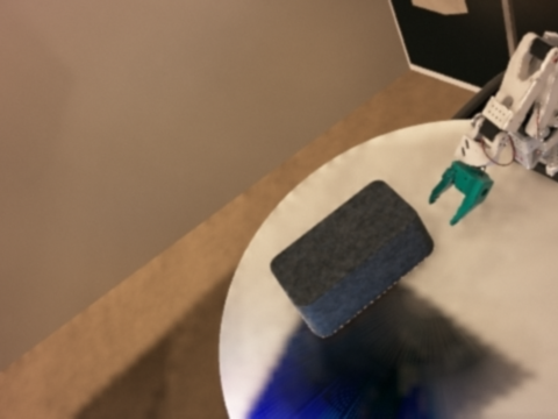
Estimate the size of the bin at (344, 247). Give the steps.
Actual size ≈ 23.5 cm
Edge pixels: (292, 303), (413, 209)
Size in the image = √((413 − 292)² + (303 − 209)²) = 153 px
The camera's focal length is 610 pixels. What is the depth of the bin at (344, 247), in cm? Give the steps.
Depth = focal length × actual size ÷ size in the image = 610 × 23.5 ÷ 153 = 93.7 cm
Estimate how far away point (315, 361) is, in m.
0.963
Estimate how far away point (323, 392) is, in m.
0.929
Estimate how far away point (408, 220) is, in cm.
94.2
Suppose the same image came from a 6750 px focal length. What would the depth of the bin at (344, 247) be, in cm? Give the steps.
Depth = focal length × actual size ÷ size in the image = 6750 × 23.5 ÷ 153 = 1036.8 cm
